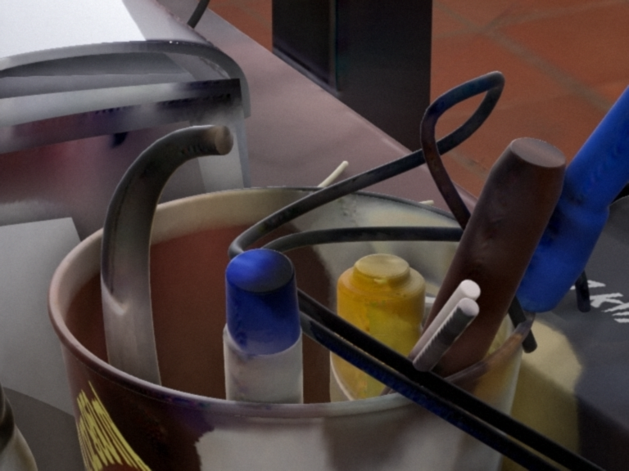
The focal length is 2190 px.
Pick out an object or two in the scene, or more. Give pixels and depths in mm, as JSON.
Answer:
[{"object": "thin stick", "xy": [449, 328], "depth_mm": 509}]

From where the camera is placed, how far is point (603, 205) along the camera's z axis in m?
0.55

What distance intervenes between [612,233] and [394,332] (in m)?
0.09

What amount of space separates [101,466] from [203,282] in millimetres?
89

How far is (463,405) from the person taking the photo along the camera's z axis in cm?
51.9

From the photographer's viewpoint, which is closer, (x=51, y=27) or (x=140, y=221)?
(x=140, y=221)

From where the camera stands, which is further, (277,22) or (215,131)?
(277,22)

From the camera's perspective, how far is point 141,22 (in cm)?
69.5

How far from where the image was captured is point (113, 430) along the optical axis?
556mm

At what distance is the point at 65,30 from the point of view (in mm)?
678

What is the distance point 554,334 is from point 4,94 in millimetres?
183

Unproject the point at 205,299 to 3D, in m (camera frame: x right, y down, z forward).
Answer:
(-0.032, 0.019, 0.645)

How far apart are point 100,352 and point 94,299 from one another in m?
0.02

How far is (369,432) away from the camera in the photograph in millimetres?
535

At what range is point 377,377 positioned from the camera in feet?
1.73

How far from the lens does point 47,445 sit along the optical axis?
0.65 meters

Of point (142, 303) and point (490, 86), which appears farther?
point (142, 303)

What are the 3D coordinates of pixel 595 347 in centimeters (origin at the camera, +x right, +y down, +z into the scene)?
(7.8, 3.1, 60.5)
